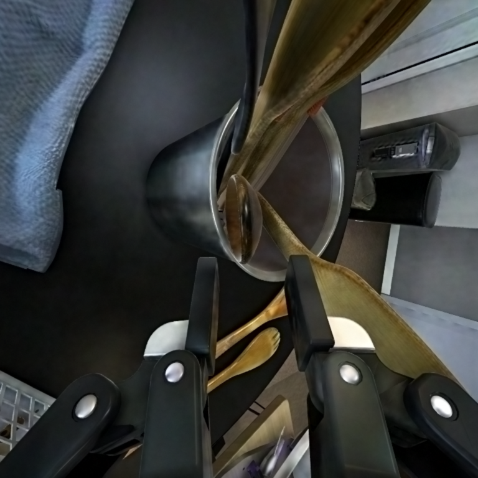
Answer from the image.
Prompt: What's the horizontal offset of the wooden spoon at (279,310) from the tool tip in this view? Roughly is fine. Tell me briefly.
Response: Around 7 cm right.

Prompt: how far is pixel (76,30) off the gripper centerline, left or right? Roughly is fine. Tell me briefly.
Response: Approximately 14 cm left.

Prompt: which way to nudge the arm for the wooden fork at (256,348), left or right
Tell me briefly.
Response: Right!

